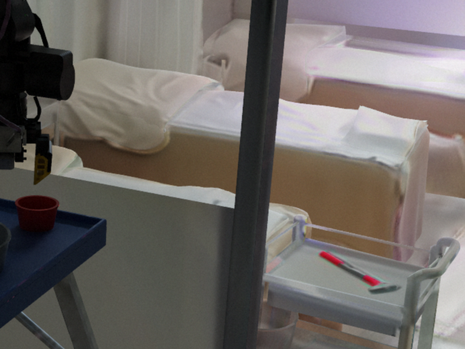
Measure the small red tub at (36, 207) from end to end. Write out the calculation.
Actual span ≈ 6.2 cm
Endpoints: (17, 213), (56, 213)
Span in the image = 56 - 17 = 39 px
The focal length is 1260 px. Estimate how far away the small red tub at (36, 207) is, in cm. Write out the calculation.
Depth = focal length × actual span / span in the image = 1260 × 6.2 / 39 = 200.3 cm
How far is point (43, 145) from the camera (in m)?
1.918
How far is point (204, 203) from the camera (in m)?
2.274
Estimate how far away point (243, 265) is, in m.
2.236
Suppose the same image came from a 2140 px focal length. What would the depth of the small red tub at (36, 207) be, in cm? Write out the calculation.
Depth = focal length × actual span / span in the image = 2140 × 6.2 / 39 = 340.2 cm
